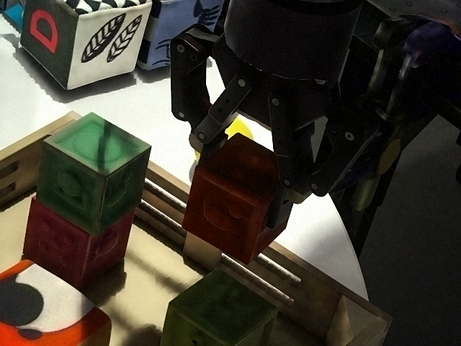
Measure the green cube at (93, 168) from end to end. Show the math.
Physical size ≈ 7.3 cm
Edge pixels: (65, 219), (117, 126)
Apparent size = √((117 - 65)² + (219 - 126)²) = 107 px
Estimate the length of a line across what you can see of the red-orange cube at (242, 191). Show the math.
Physical size ≈ 7.4 cm
Edge pixels: (212, 245), (268, 148)
Apparent size = √((268 - 212)² + (245 - 148)²) = 112 px
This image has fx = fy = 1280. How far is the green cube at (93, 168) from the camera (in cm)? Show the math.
Distance from the camera = focal length · physical size / apparent size = 1280 · 7.3 / 107 = 87.3 cm
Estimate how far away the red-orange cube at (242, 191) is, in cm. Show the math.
Distance from the camera = focal length · physical size / apparent size = 1280 · 7.4 / 112 = 84.6 cm
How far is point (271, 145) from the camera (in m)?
1.111
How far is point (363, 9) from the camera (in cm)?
126.7
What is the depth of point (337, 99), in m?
0.773
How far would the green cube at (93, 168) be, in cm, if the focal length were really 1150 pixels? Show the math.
Distance from the camera = focal length · physical size / apparent size = 1150 · 7.3 / 107 = 78.5 cm
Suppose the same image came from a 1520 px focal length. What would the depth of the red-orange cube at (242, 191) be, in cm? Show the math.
Distance from the camera = focal length · physical size / apparent size = 1520 · 7.4 / 112 = 100.4 cm
